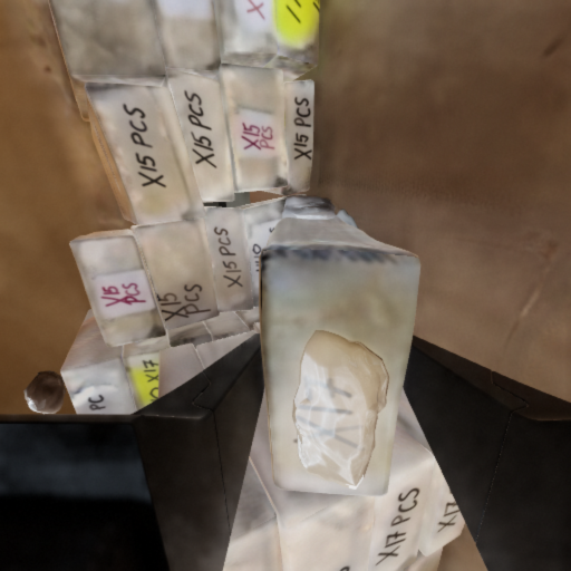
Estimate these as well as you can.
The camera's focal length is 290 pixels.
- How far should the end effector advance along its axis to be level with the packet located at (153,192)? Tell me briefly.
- About 13.1cm.
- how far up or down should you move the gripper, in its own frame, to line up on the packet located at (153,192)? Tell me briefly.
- You'd move 5.3cm up.
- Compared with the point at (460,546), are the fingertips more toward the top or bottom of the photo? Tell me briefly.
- The fingertips are nearer the top of the photo than the point at (460,546).
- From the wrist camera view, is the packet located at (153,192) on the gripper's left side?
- Yes.
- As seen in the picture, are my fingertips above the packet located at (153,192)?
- No.
